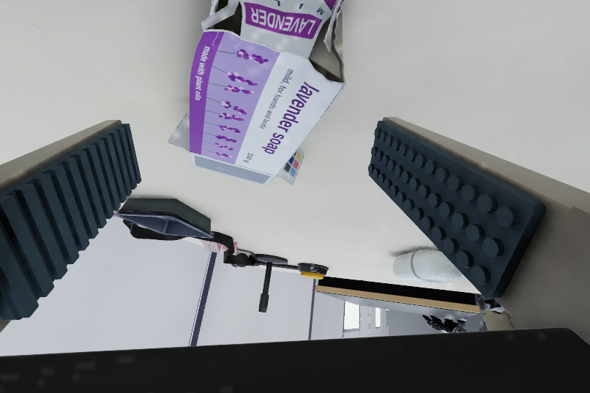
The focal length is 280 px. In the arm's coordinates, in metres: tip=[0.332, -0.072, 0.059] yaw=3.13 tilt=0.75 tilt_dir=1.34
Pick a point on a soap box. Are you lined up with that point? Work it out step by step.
Soap box: at (237, 102)
Where the gripper would land if lowered straight down: (264, 94)
Offset right in the picture ≈ -0.011 m
Offset up in the picture ≈ -0.008 m
Picture right, in the arm's axes = (cos(yaw), sin(yaw)) = (cos(3.13), sin(3.13)) = (-1.000, 0.012)
Picture up, in the arm's axes = (-sin(yaw), cos(yaw)) = (-0.012, -1.000)
Move = offset right × picture right + offset up × picture up = -0.011 × (-1.000, 0.012) + (-0.008) × (-0.012, -1.000) = (0.011, 0.008) m
Goal = tip + move = (0.332, -0.072) + (0.011, 0.008) = (0.343, -0.064) m
Distance to move = √(0.011² + 0.008²) = 0.014 m
Lined up (within 0.02 m)? 0.014 < 0.02, so yes
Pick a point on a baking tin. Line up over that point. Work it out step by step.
Baking tin: at (162, 226)
Where the gripper would land if lowered straight down: (264, 94)
Offset right in the picture ≈ -0.174 m
Offset up in the picture ≈ -0.405 m
Picture right, in the arm's axes = (cos(yaw), sin(yaw)) = (cos(3.13), sin(3.13)) = (-1.000, 0.012)
Picture up, in the arm's axes = (-sin(yaw), cos(yaw)) = (-0.012, -1.000)
Move = offset right × picture right + offset up × picture up = -0.174 × (-1.000, 0.012) + (-0.405) × (-0.012, -1.000) = (0.179, 0.403) m
Goal = tip + move = (0.332, -0.072) + (0.179, 0.403) = (0.511, 0.331) m
Distance to move = √(0.179² + 0.403²) = 0.441 m
Lined up already (within 0.02 m)? 0.441 ≥ 0.02, so no
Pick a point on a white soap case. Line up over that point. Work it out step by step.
White soap case: at (403, 269)
Where the gripper would land if lowered straight down: (264, 94)
Offset right in the picture ≈ 0.240 m
Offset up in the picture ≈ -0.377 m
Picture right, in the arm's axes = (cos(yaw), sin(yaw)) = (cos(3.13), sin(3.13)) = (-1.000, 0.012)
Picture up, in the arm's axes = (-sin(yaw), cos(yaw)) = (-0.012, -1.000)
Move = offset right × picture right + offset up × picture up = 0.240 × (-1.000, 0.012) + (-0.377) × (-0.012, -1.000) = (-0.235, 0.380) m
Goal = tip + move = (0.332, -0.072) + (-0.235, 0.380) = (0.097, 0.308) m
Distance to move = √((-0.235)² + 0.380²) = 0.447 m
Lined up already (within 0.02 m)? 0.447 ≥ 0.02, so no
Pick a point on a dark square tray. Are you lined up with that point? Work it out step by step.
Dark square tray: at (191, 216)
Where the gripper would land if lowered straight down: (264, 94)
Offset right in the picture ≈ -0.104 m
Offset up in the picture ≈ -0.316 m
Picture right, in the arm's axes = (cos(yaw), sin(yaw)) = (cos(3.13), sin(3.13)) = (-1.000, 0.012)
Picture up, in the arm's axes = (-sin(yaw), cos(yaw)) = (-0.012, -1.000)
Move = offset right × picture right + offset up × picture up = -0.104 × (-1.000, 0.012) + (-0.316) × (-0.012, -1.000) = (0.108, 0.315) m
Goal = tip + move = (0.332, -0.072) + (0.108, 0.315) = (0.440, 0.243) m
Distance to move = √(0.108² + 0.315²) = 0.333 m
Lined up (within 0.02 m)? 0.333 ≥ 0.02, so no
